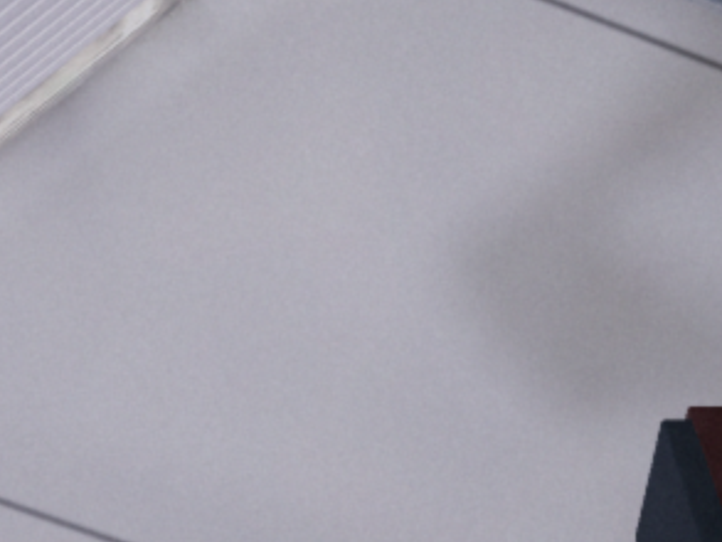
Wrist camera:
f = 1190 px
Input: What's the camera depth reading for the spot at pixel x=705, y=410?
Output: Maybe 12.6 centimeters.
Input: please estimate depth for the spot at pixel x=673, y=496
Output: Roughly 12.2 centimeters from the viewpoint.
Input: Measure how far the spot at pixel x=705, y=410 and the spot at pixel x=688, y=474 are from each other.
Output: It comes to 0.9 centimeters.
Input: Range to the spot at pixel x=718, y=461?
Output: Somewhere near 12.0 centimeters.
Input: From this vantage point, how far off is the spot at pixel x=676, y=525?
Output: Roughly 12.1 centimeters from the viewpoint.
Input: Judge whether the spot at pixel x=688, y=474 lies more than 20 centimeters away from the camera.
Output: No
Input: depth of the spot at pixel x=715, y=508
Output: Looks like 11.6 centimeters.
Input: is the spot at pixel x=720, y=501 further away than 9 centimeters from cam
Output: Yes
